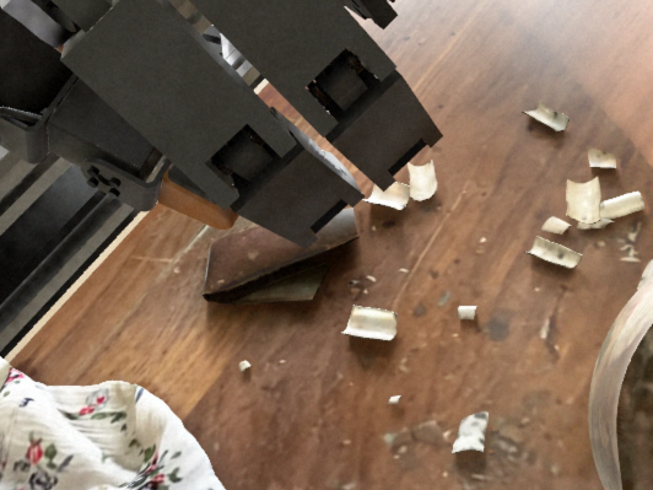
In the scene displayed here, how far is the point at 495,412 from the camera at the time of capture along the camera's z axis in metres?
0.277

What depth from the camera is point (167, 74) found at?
0.660 ft

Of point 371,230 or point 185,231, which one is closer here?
point 371,230

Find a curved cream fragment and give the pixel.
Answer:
(560, 254)

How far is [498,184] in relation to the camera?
0.335 metres

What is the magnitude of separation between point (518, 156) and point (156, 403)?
16.5cm

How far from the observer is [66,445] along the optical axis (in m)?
0.301

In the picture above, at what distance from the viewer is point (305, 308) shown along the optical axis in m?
0.322

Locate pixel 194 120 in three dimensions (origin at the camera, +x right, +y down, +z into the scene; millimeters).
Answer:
(-31, -29, 208)

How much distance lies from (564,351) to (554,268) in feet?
0.111

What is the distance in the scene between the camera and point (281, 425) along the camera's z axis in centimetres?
29.3

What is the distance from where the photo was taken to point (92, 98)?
0.300 m

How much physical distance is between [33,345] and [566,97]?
0.235m

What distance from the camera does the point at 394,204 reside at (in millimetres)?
340

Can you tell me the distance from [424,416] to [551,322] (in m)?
0.053

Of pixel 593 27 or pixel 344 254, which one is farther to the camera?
pixel 593 27

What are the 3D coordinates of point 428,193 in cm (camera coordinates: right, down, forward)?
(4.0, -2.0, 33.9)
